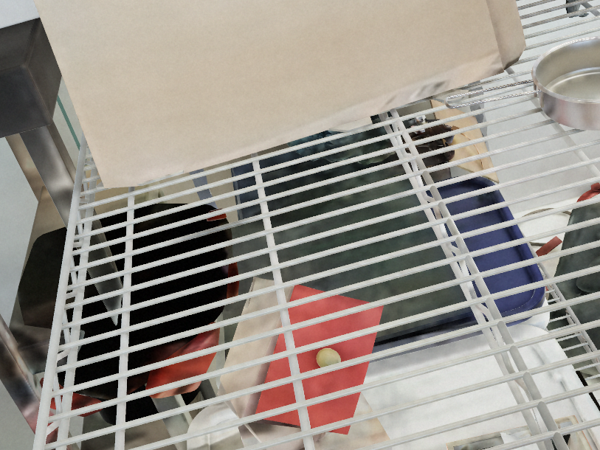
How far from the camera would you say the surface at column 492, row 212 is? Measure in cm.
112.6 cm.

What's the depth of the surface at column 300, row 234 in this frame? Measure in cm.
117.0 cm.

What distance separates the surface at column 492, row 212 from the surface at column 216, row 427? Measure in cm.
76.9 cm.

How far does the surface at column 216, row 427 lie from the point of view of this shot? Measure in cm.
43.6 cm.

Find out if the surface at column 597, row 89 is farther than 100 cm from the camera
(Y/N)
N.

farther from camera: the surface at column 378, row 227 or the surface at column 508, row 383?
The surface at column 378, row 227.

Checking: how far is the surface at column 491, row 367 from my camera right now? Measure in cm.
96.9 cm.

